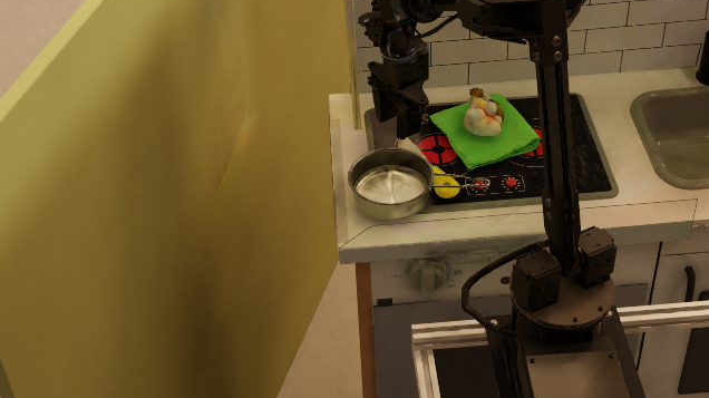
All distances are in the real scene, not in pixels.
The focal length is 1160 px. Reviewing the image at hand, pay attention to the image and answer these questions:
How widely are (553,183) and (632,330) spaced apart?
26.2 cm

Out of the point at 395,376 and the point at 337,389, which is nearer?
the point at 395,376

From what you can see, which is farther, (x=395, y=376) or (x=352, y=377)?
(x=352, y=377)

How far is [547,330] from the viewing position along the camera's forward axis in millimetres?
1095

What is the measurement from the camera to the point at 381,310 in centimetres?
138.1

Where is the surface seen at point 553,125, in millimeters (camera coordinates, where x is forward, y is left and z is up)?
(1009, -173, 64)

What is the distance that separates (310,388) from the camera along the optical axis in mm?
2007

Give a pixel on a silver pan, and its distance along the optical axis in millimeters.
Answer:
(390, 184), 1363 millimeters

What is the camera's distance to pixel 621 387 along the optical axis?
107.1 cm

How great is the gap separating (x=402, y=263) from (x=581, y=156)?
0.834 feet

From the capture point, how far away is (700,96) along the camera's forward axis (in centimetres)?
147.1

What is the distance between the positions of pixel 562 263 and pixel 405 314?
0.343 meters

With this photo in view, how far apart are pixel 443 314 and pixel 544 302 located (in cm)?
31.3

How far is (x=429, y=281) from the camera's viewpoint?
4.353 feet

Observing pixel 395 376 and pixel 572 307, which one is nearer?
pixel 572 307

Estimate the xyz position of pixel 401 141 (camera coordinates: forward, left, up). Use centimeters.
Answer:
(141.8, -5.8, 7.1)

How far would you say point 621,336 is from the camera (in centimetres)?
119.6

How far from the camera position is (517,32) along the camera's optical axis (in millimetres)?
970
